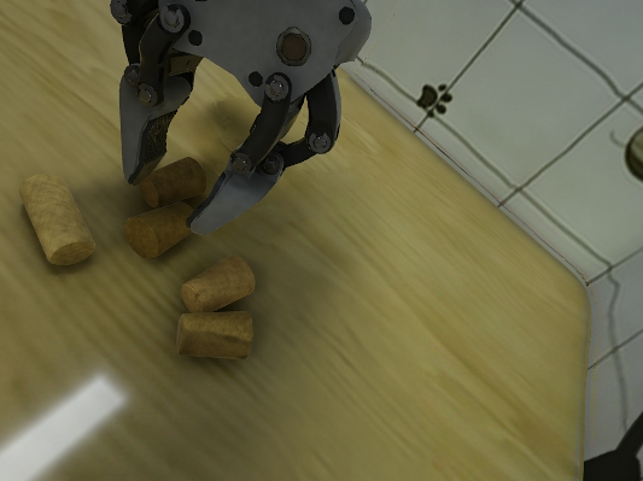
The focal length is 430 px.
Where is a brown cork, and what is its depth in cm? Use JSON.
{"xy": [155, 224], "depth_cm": 20.3}
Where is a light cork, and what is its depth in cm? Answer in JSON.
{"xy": [59, 227], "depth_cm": 18.2}
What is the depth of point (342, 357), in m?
0.237
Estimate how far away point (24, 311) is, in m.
0.174
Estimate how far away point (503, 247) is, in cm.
40.3
